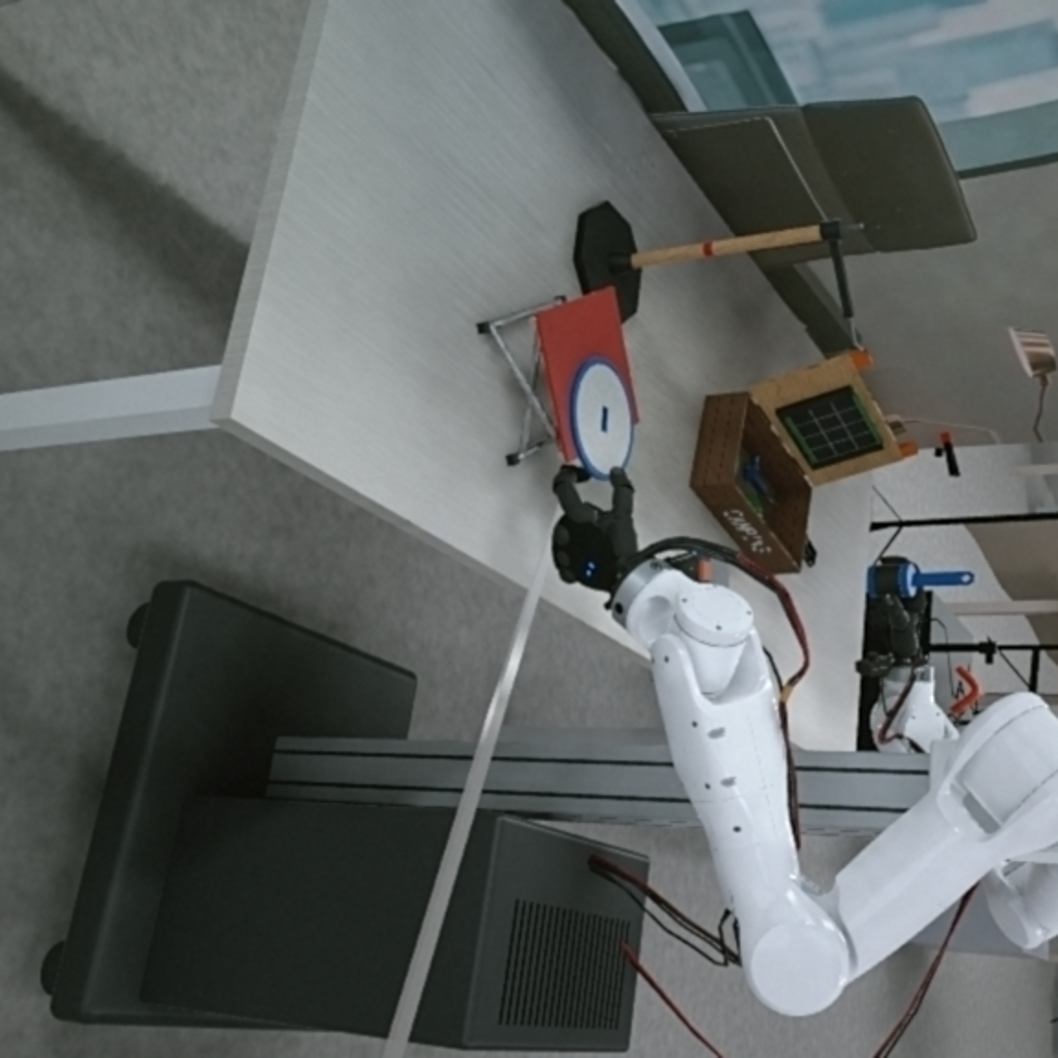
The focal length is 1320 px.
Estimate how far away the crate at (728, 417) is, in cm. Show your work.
True size ≈ 28.8 cm
Edges: (713, 516), (868, 389)
Apparent size = sqrt((868 - 713)^2 + (516 - 389)^2) = 200 px
Distance from the camera = focal length * true size / apparent size = 1320 * 28.8 / 200 = 190.1 cm
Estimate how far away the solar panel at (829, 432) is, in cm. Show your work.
True size ≈ 11.5 cm
Edges: (801, 446), (868, 414)
Apparent size = sqrt((868 - 801)^2 + (446 - 414)^2) = 74 px
Distance from the camera = focal length * true size / apparent size = 1320 * 11.5 / 74 = 205.1 cm
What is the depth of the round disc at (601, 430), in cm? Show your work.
True size ≈ 13.6 cm
Edges: (601, 358), (601, 480)
Apparent size = 480 - 358 = 122 px
Distance from the camera = focal length * true size / apparent size = 1320 * 13.6 / 122 = 147.1 cm
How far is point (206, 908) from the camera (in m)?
1.686
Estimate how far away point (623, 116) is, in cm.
171.5
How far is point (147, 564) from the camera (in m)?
1.912
